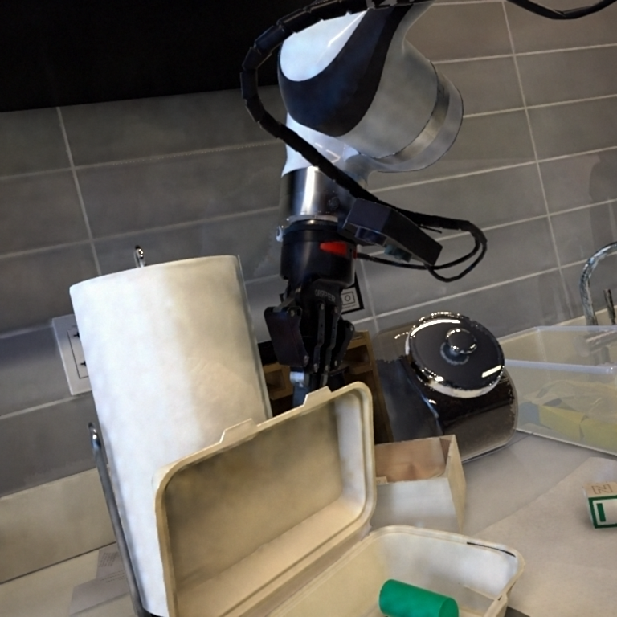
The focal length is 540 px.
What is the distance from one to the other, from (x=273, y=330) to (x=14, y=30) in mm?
408

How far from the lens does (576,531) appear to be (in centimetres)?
49.8

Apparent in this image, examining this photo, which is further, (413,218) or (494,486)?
(494,486)

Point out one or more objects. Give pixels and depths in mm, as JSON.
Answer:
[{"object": "metal paper towel holder", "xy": [101, 469], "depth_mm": 446}, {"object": "faucet spout", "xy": [585, 273], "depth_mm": 940}]

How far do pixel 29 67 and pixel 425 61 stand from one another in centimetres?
46.5

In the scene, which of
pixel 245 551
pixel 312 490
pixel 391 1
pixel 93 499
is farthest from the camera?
pixel 93 499

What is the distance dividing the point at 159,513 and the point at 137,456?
102 mm

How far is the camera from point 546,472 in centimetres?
63.7

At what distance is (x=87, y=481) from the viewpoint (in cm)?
72.5

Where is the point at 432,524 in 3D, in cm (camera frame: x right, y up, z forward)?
(12.5, -21.7, 54.1)

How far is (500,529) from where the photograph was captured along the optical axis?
521 mm

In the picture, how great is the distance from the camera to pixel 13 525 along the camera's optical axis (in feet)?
2.279

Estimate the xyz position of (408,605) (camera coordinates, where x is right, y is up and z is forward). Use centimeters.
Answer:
(7.6, -22.6, 41.0)

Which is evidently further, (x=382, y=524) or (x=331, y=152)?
(x=382, y=524)

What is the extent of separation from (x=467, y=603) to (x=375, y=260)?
34.2 cm

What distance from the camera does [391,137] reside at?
448 mm

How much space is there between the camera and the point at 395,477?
67.6 centimetres

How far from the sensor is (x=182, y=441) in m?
0.428
